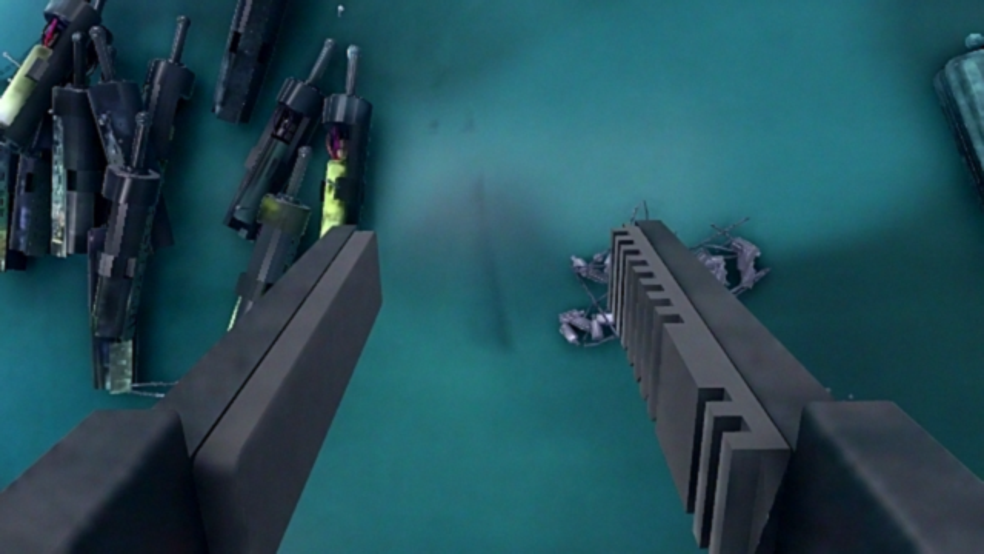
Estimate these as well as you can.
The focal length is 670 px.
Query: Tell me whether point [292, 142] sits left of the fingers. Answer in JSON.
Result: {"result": true}
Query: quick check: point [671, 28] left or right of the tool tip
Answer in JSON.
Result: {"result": "right"}
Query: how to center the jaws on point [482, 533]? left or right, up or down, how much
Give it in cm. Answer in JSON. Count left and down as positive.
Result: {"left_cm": 0.8, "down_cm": 21.5}
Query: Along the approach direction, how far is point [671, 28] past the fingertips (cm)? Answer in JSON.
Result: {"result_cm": 28.8}
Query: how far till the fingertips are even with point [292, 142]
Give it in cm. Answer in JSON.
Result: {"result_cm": 29.7}
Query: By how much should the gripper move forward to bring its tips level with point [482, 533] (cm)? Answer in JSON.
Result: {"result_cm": 18.8}
